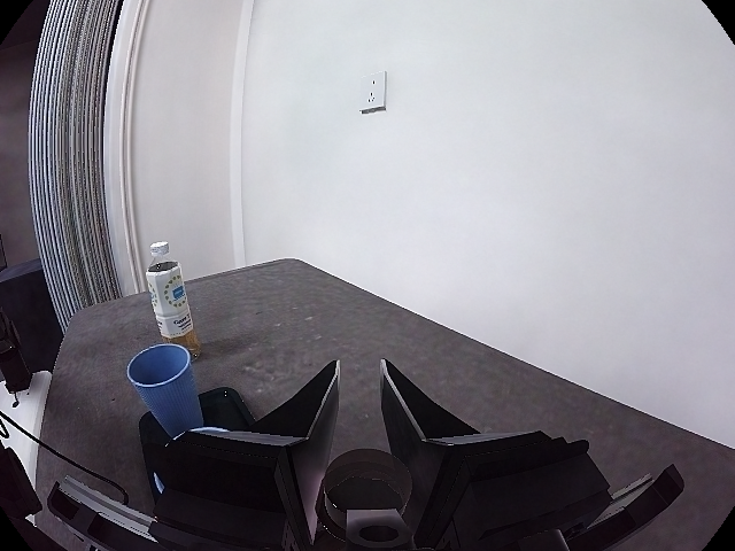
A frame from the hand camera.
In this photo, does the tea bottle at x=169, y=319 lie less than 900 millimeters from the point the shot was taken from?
Yes
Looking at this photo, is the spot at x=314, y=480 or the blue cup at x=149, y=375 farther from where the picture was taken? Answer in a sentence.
The blue cup at x=149, y=375 is further.
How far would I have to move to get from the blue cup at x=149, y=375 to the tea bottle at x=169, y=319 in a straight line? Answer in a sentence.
I'd say 134 millimeters.
